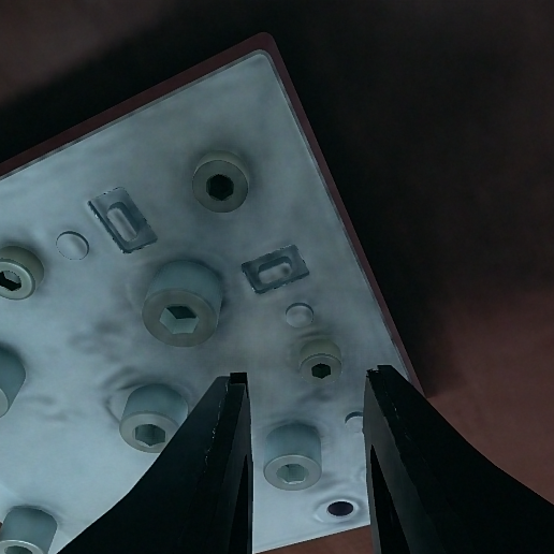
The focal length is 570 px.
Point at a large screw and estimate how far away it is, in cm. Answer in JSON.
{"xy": [297, 446], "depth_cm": 11.7}
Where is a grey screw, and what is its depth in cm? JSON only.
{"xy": [5, 279], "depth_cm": 9.5}
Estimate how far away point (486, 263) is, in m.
0.14
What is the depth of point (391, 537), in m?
0.09
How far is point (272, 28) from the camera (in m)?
0.11
